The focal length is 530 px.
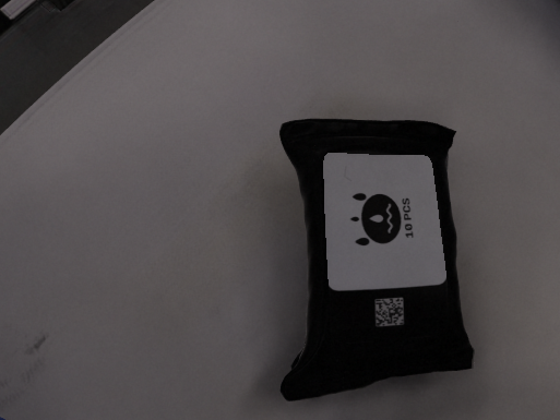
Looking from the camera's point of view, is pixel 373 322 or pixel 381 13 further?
pixel 381 13

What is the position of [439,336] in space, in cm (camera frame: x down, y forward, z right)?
(5.9, 23.3, 7.1)

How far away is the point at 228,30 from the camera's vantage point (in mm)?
371

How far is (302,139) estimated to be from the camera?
26.1 cm

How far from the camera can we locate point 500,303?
275mm

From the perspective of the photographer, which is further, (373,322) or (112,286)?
(112,286)

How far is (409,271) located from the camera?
0.23 m

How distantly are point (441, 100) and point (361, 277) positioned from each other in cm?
15.8

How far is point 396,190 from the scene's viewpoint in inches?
9.58

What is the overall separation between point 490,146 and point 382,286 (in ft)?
0.46

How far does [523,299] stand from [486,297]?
0.02 meters

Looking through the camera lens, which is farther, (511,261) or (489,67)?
(489,67)

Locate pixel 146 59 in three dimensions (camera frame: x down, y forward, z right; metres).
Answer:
(-0.106, 0.366, -0.098)

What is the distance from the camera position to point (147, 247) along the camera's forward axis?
12.12 inches

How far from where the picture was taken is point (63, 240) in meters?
0.31

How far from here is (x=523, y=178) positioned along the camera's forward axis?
0.30 meters

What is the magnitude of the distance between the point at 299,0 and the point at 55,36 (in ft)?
4.20
